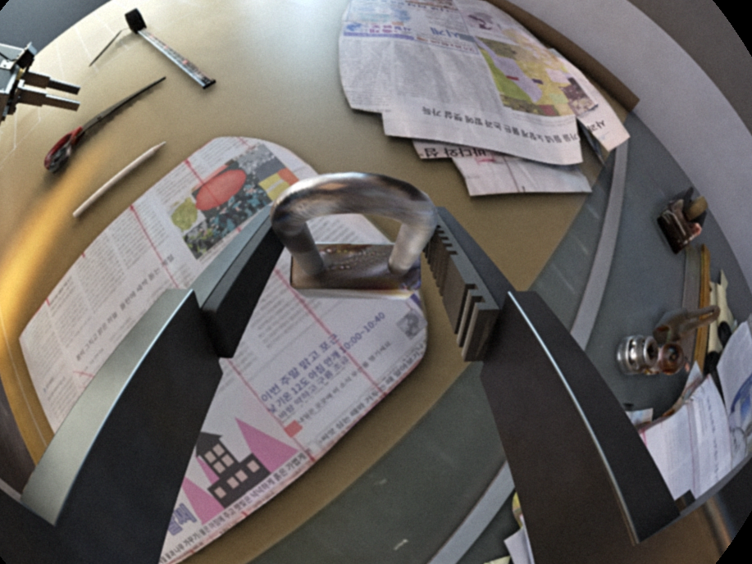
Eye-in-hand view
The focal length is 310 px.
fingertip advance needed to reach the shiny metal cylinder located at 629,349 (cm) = 7.5
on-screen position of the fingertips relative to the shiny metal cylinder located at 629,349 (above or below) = above
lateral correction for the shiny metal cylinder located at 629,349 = right
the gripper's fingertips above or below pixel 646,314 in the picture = above
